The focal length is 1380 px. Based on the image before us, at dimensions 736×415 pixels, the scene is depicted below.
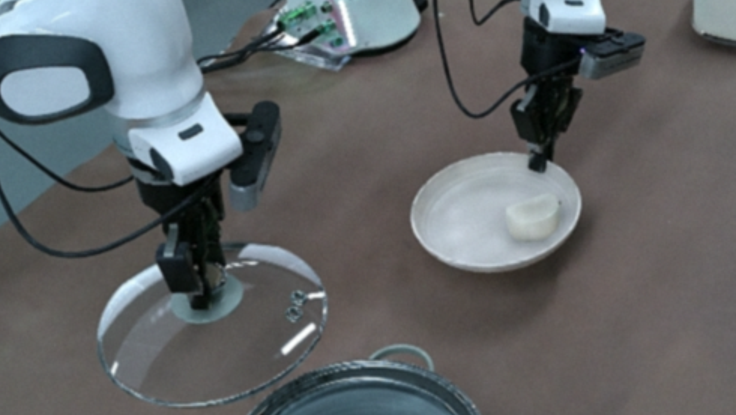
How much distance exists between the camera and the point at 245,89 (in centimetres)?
201.3

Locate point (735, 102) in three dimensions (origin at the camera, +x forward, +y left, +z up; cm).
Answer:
(179.5, -48.6, 13.8)

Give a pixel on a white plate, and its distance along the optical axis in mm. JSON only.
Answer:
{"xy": [475, 188], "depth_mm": 1655}

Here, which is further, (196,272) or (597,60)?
(597,60)

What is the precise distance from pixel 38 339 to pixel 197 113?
1.961ft

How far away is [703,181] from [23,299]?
85.3 centimetres

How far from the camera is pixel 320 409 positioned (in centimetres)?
134.0

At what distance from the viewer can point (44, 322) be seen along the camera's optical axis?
5.542ft

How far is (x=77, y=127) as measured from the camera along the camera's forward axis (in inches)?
132.19

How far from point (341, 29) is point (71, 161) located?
141.3 centimetres

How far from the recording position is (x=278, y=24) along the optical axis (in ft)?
6.54

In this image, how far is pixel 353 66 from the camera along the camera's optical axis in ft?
6.60

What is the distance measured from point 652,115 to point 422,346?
19.38 inches

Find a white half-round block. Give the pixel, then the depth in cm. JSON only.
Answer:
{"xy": [545, 209], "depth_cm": 155.3}

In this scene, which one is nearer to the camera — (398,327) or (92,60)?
(92,60)

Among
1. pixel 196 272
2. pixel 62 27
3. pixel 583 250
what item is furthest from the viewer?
pixel 583 250

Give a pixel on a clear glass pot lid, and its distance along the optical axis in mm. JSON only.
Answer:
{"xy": [152, 337], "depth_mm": 1319}

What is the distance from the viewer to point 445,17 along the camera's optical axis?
2074 mm

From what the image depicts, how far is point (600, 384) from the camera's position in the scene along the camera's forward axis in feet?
4.79

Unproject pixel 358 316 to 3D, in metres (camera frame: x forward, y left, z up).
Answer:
(1.602, 0.011, -0.126)
